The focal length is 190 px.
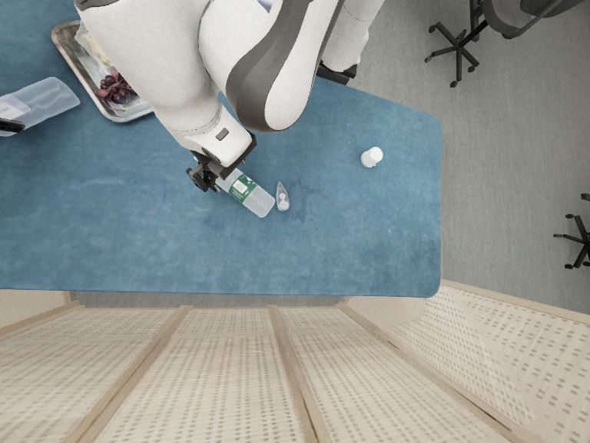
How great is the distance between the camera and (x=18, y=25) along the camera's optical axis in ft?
1.392

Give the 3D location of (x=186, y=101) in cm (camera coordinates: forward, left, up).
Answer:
(22.0, 12.9, 14.1)

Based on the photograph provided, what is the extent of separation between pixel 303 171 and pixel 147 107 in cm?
43.8

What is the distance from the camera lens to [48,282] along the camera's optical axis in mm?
396

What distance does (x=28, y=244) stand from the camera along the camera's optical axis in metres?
0.394

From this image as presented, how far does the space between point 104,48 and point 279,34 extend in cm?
15.8

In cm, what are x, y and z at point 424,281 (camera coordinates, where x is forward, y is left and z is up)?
(65.4, -45.5, -20.9)

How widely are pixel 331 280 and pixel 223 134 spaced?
1.555ft

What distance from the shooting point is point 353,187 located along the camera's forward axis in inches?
24.19

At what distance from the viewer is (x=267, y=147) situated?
551 mm

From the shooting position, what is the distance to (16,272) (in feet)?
1.264

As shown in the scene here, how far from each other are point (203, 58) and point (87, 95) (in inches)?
18.68

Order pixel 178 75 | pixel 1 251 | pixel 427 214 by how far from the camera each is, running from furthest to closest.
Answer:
pixel 427 214 > pixel 1 251 > pixel 178 75

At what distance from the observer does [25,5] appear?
0.432m

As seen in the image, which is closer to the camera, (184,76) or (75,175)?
(184,76)

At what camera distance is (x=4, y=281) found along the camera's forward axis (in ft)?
1.244

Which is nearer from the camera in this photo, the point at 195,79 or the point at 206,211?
the point at 195,79
